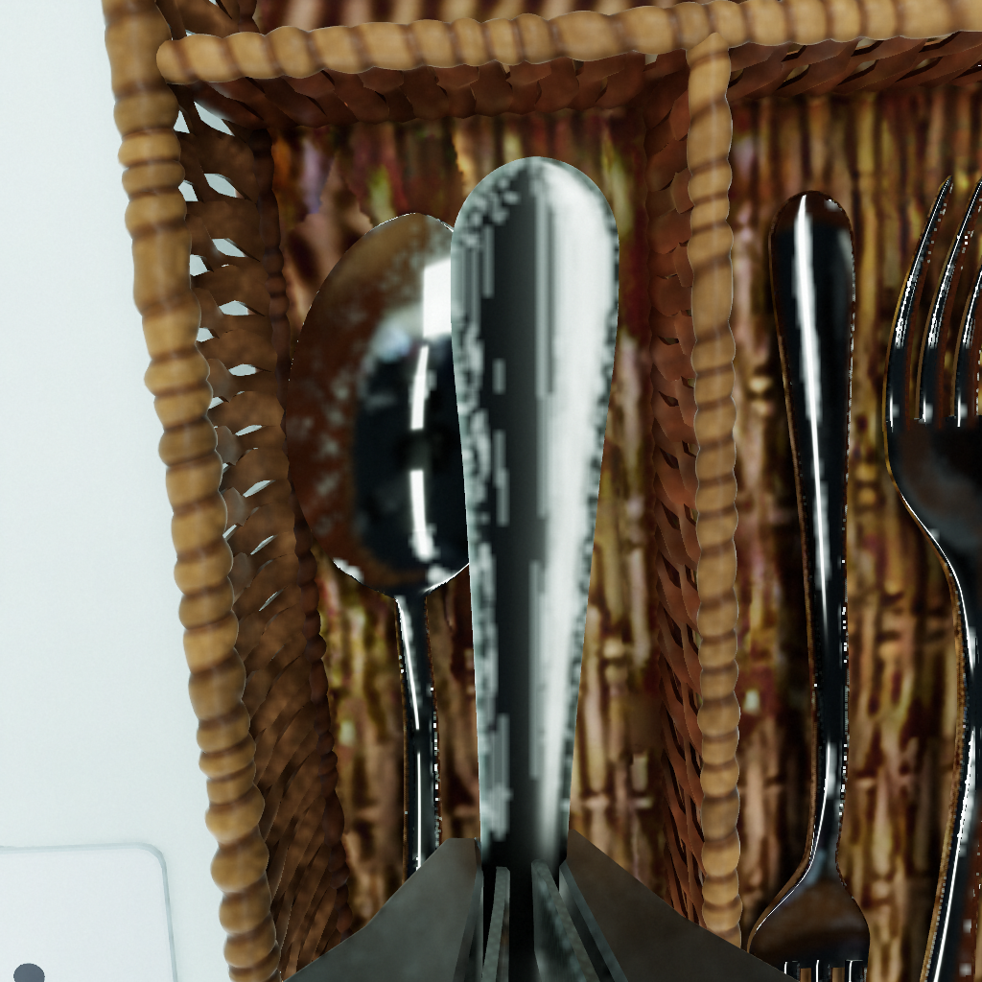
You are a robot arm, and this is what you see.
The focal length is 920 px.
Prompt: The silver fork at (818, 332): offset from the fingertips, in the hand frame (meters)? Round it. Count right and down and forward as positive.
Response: (0.05, -0.06, 0.07)

